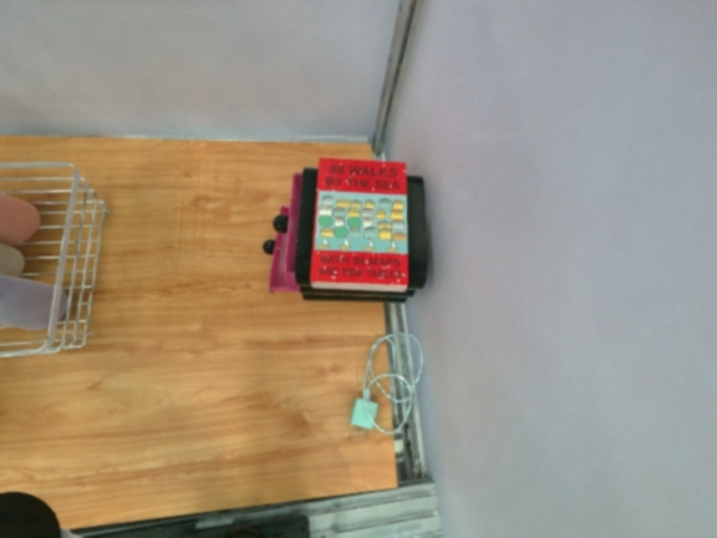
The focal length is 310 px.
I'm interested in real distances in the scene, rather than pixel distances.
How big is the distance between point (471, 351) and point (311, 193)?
12.43 inches

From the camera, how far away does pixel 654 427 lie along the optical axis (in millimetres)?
160

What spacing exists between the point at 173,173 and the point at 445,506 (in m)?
0.808

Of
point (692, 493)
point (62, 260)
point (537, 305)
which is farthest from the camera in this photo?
point (62, 260)

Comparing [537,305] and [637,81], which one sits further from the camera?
[537,305]

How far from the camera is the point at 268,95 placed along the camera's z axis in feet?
2.073

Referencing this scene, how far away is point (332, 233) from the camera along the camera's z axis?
0.435 m

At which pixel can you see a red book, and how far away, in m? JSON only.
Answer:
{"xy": [376, 194], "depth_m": 0.455}

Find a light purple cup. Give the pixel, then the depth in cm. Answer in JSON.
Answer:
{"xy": [18, 300], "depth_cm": 47.2}

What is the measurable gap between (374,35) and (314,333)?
1.767 ft

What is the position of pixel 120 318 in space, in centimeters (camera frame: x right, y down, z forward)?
(-42.9, 8.9, 57.7)

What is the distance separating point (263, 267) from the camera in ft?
2.051

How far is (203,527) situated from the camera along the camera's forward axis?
1.625 ft

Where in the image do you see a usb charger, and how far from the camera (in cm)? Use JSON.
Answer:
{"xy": [359, 414], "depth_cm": 53.6}

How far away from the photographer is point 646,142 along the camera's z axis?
0.155 meters

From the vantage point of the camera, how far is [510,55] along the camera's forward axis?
0.261m

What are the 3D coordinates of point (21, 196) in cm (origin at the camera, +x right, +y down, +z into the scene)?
(-65.1, -14.2, 62.8)

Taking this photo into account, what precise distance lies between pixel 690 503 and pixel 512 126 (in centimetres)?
27.0

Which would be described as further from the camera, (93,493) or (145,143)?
(145,143)

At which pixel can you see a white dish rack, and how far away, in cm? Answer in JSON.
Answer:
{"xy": [86, 189], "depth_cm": 54.7}

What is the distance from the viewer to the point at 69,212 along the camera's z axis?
50.4cm
